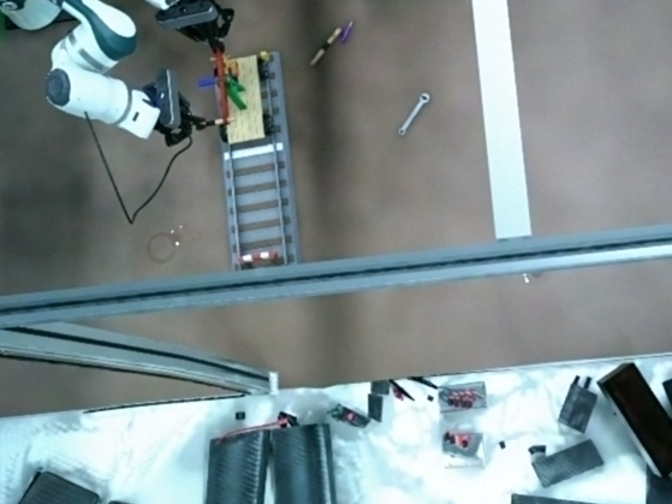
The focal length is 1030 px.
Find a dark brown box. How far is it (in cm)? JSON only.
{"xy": [662, 446], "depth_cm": 204.8}
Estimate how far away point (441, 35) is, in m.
2.390
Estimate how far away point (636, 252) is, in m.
1.007
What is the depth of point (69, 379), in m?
2.329
